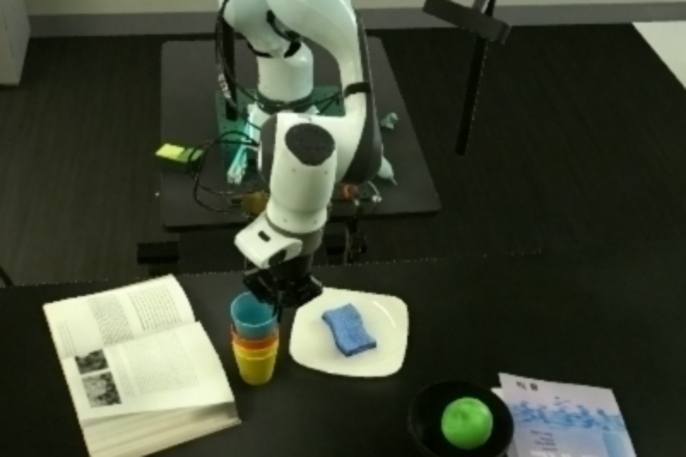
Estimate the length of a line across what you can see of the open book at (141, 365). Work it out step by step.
Actual size ≈ 23.9 cm
Edges: (70, 388), (211, 344)
Size in the image = sqrt((211 - 70)^2 + (388 - 344)^2) = 148 px
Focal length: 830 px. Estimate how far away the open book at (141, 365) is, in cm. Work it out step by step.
Distance = focal length * actual size / size in the image = 830 * 23.9 / 148 = 134.0 cm
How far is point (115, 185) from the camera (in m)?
2.994
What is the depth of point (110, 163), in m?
3.085
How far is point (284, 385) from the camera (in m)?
1.457
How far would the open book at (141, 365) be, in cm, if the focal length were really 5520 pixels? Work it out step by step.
Distance = focal length * actual size / size in the image = 5520 * 23.9 / 148 = 891.4 cm
